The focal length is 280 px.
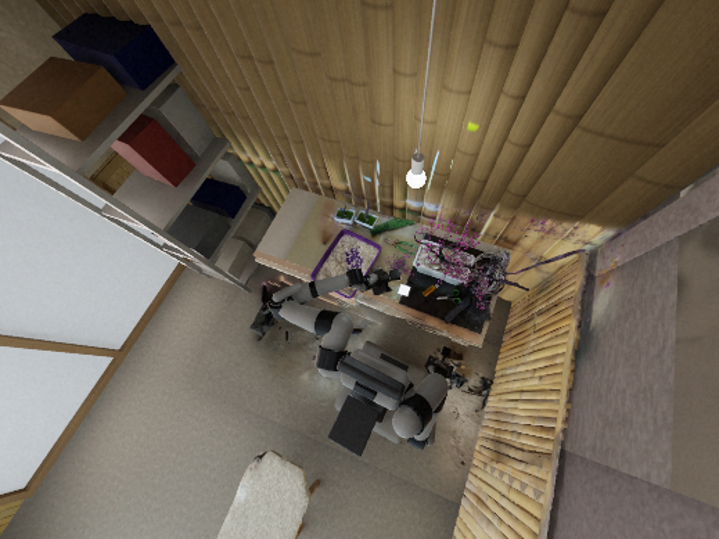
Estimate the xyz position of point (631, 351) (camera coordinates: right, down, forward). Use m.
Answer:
(0.873, 0.261, 0.829)

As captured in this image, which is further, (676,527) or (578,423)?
(578,423)

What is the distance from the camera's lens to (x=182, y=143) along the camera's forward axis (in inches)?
63.66

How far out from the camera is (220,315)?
232.7cm

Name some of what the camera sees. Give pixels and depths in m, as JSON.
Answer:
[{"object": "off-white speckled slab", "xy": [255, 523], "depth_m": 1.419}, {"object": "artificial purple flower tree", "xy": [471, 269], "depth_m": 1.066}]

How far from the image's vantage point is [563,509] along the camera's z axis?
2.933 feet

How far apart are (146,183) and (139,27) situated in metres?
0.723

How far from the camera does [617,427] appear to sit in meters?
0.783

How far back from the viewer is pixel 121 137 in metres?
1.353

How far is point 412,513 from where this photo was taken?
1684 millimetres

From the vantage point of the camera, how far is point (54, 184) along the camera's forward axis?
4.583 ft

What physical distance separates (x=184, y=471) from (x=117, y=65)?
2.250 m

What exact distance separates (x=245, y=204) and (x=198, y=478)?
71.83 inches

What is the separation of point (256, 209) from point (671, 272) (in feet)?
8.034

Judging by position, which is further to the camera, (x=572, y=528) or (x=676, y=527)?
(x=572, y=528)

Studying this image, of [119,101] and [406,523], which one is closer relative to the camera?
[119,101]

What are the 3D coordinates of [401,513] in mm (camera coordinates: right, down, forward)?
(262, 1473, 1692)

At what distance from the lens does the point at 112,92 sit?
1.221 meters
